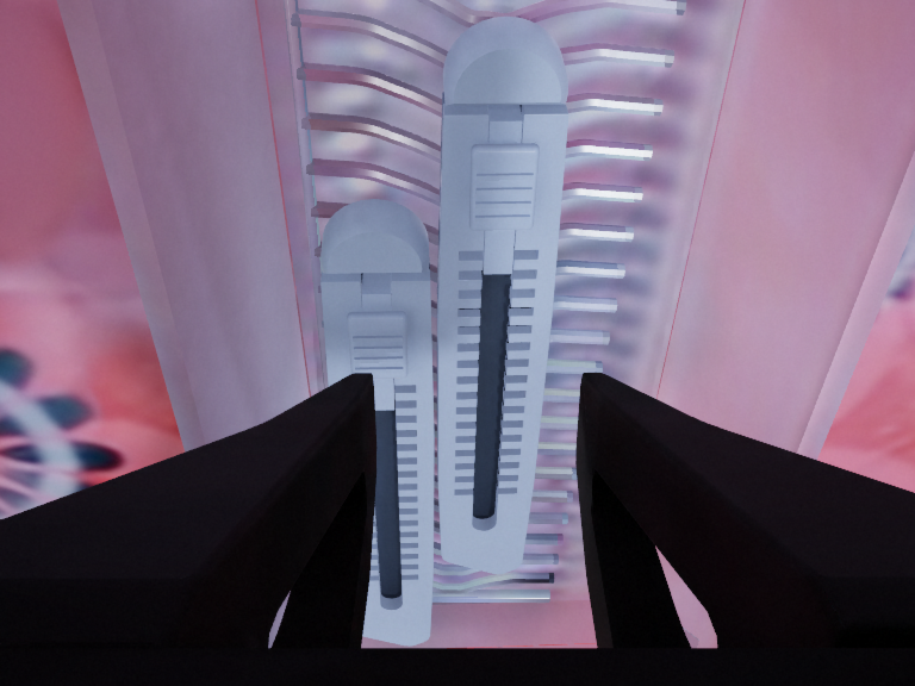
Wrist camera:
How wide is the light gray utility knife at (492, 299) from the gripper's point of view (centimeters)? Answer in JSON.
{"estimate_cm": 2.3}

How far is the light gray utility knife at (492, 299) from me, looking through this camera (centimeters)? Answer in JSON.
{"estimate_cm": 20.2}

